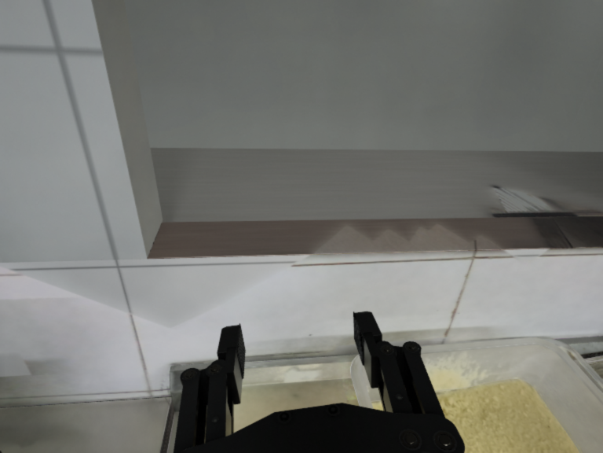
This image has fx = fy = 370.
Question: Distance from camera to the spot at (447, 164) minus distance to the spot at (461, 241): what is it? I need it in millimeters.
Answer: 467 mm

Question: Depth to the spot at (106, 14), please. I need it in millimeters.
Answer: 433 mm

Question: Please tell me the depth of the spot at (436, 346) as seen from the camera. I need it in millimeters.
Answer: 575 mm

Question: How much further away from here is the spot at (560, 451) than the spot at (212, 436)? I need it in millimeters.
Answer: 411 mm

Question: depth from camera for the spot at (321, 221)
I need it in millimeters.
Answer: 699 mm

